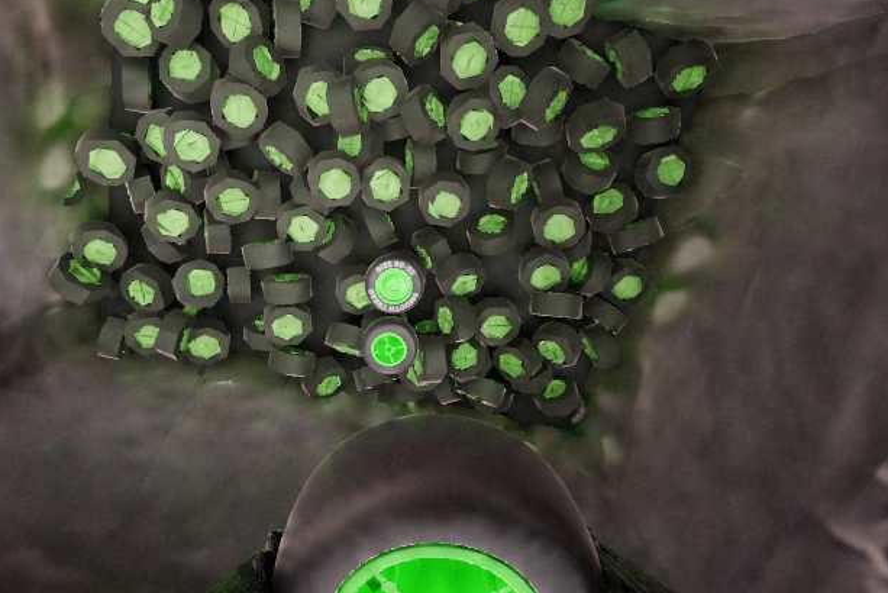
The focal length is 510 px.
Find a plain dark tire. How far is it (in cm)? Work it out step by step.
Pixel: (484, 509)
Edge pixels: (272, 578), (604, 578)
Span in the image = 604 − 272 = 332 px
True span ≈ 4.6 cm
Distance from the camera = focal length × true span ÷ span in the image = 510 × 4.6 ÷ 332 = 7.1 cm
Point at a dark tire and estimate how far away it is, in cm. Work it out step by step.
Pixel: (390, 324)
Edge pixels: (389, 316), (389, 374)
Span in the image = 374 − 316 = 58 px
True span ≈ 5.2 cm
Distance from the camera = focal length × true span ÷ span in the image = 510 × 5.2 ÷ 58 = 45.7 cm
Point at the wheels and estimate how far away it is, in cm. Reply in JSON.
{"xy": [242, 16], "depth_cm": 42.3}
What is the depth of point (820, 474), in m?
0.296
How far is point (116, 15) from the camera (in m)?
0.417
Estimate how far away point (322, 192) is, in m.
0.448
